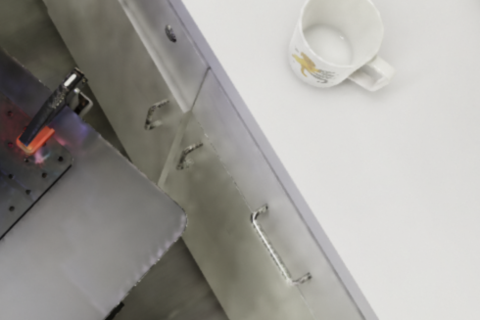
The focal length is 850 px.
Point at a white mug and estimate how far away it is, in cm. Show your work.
Position in the image: (329, 40)
Edges: (294, 33), (382, 40)
Size in pixels = sqrt((382 - 294)^2 + (40 - 33)^2) = 88 px
Physical size ≈ 9.6 cm
Distance from the camera = focal length * physical size / size in pixels = 850 * 9.6 / 88 = 92.7 cm
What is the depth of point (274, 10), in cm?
99.7
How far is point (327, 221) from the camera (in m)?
0.945
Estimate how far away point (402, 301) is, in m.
0.937
